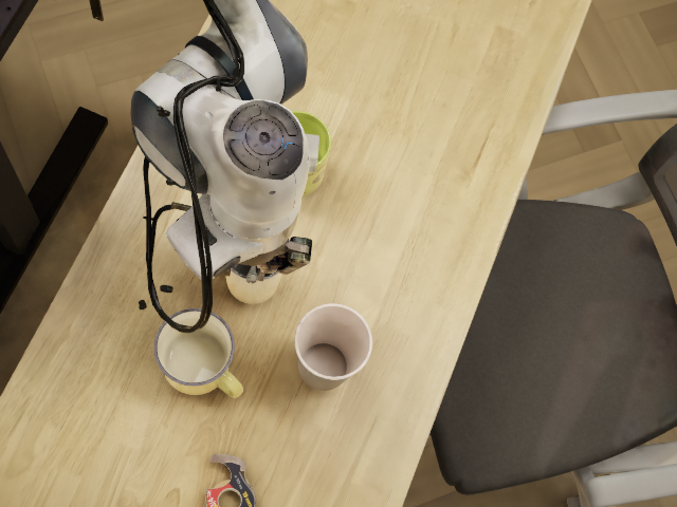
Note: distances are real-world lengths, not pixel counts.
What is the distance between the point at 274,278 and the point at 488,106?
0.453 meters

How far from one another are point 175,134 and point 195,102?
0.110 ft

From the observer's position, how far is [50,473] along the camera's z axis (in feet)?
4.105

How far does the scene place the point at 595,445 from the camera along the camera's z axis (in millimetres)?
1562

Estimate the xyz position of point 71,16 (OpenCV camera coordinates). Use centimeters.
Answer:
(-58.0, -51.6, 222.8)

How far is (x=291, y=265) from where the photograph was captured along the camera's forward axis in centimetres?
112.9

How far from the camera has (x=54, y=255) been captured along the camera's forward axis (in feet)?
6.703

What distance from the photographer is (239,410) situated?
130.2 centimetres

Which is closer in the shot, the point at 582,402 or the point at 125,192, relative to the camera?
the point at 125,192

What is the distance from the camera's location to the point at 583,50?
234.3cm

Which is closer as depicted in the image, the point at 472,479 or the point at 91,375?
the point at 91,375

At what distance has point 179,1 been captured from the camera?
2270 millimetres

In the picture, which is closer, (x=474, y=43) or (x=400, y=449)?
(x=400, y=449)

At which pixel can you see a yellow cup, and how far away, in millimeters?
(193,361), 1308 millimeters

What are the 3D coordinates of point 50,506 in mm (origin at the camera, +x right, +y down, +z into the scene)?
(-348, 306, 1238)

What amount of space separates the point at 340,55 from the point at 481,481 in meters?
0.666

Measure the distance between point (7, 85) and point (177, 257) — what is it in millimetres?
996

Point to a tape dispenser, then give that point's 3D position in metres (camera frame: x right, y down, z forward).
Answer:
[235,466], at (-0.127, 0.262, 1.260)

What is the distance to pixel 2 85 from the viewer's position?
7.071ft
